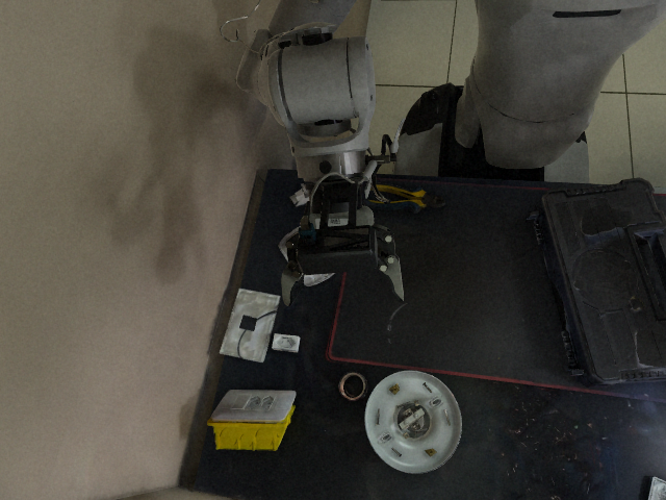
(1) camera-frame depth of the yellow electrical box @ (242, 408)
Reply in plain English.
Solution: It's roughly 66.9cm from the lens.
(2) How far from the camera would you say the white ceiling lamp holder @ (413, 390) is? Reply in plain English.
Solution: I'd say 65.3cm.
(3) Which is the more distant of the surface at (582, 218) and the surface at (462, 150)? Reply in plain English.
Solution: My answer is the surface at (462, 150).
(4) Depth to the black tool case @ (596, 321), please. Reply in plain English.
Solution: Maybe 61.9cm.
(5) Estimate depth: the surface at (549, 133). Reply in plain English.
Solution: Estimated at 75.1cm.
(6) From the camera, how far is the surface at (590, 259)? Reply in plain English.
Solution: Around 65.5cm.
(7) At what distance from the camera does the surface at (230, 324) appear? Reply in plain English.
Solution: That's 77.8cm.
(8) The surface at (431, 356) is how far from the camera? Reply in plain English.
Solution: I'd say 69.9cm.
